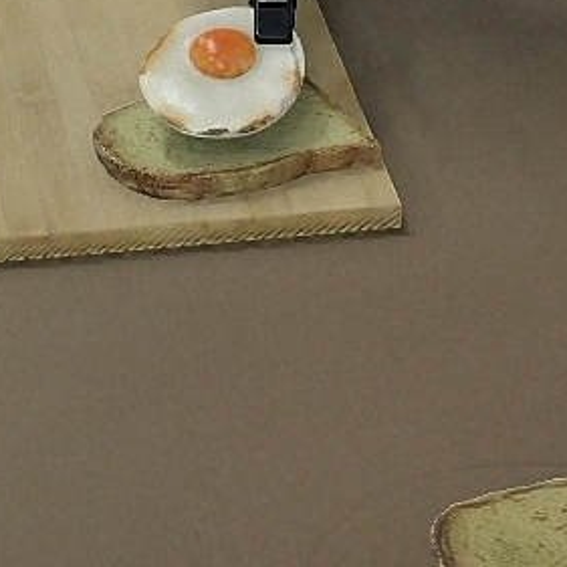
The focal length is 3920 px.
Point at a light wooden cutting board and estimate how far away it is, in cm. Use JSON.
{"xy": [49, 73], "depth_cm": 233.4}
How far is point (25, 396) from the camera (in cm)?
202.4
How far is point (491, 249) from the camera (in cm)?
216.3
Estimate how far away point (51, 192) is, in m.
2.20
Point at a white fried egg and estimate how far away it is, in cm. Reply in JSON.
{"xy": [200, 65], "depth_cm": 221.6}
